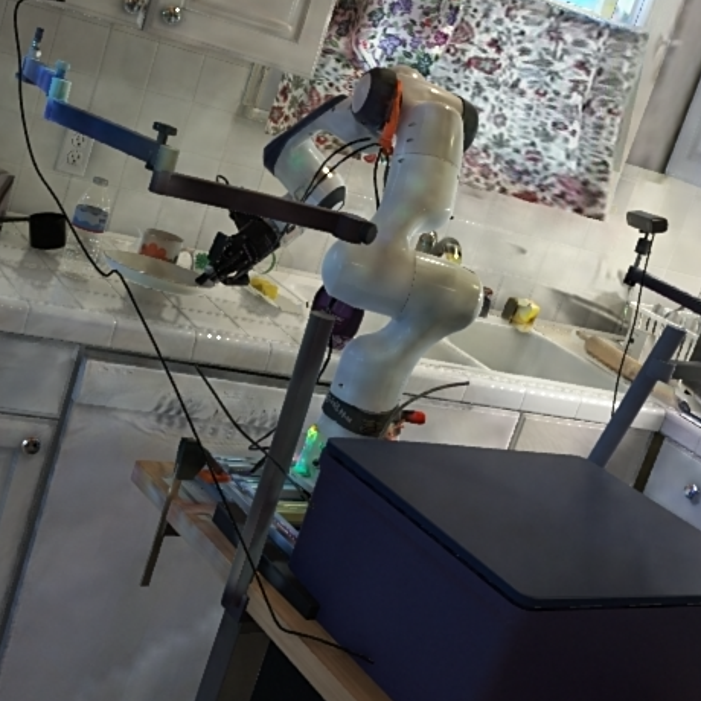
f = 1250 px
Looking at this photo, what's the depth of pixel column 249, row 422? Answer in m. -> 2.39
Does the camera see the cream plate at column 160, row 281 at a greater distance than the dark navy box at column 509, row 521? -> Yes
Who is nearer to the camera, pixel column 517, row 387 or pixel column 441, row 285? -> pixel column 441, row 285
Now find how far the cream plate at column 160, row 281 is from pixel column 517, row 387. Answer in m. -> 0.84
